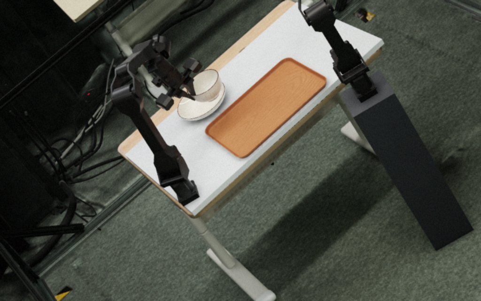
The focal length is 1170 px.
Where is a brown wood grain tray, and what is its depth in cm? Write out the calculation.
Location: (281, 85)
Opposite edges: (222, 146), (309, 67)
Size in pixels = sqrt((309 - 222)**2 + (146 - 67)**2) = 118 px
Physical size ~ 37.5 cm
Depth = focal length * physical size / size in pixels = 1170 * 37.5 / 118 = 371.8 cm
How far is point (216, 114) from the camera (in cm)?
379.4
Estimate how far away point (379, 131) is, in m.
3.483
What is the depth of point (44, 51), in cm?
549.7
